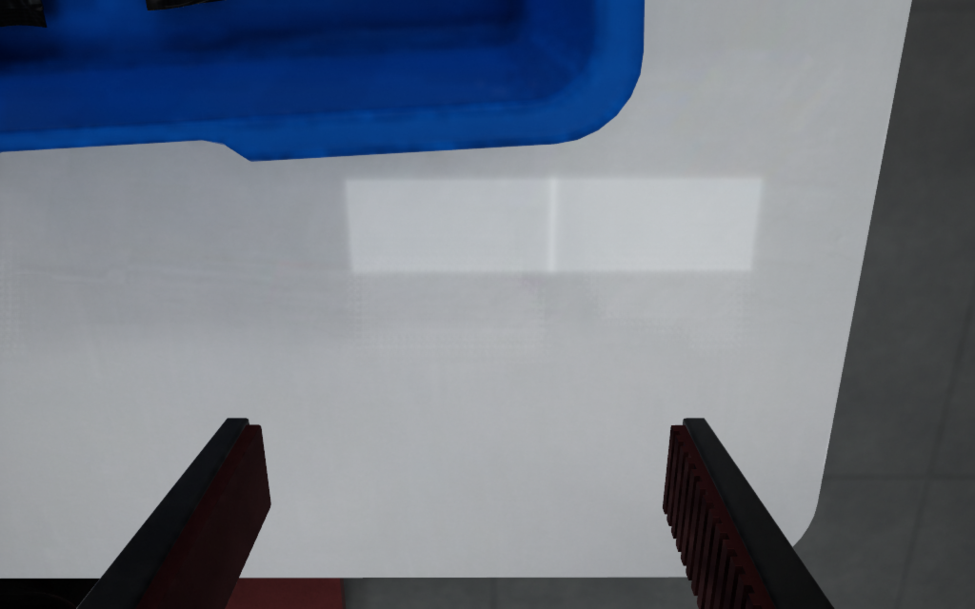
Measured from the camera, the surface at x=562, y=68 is 22 cm away.
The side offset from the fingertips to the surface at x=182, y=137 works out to 8 cm to the left.
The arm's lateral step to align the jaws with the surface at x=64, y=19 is 15 cm to the left.
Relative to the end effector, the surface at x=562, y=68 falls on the right.
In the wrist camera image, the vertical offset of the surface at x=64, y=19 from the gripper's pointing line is 9 cm up.
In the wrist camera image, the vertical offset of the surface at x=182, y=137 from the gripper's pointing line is 6 cm up.
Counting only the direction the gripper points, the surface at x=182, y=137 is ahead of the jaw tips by 6 cm.
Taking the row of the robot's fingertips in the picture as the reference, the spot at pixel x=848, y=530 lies below it.
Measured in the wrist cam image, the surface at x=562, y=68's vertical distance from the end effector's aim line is 8 cm up.
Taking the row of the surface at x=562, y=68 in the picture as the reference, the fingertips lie below it.
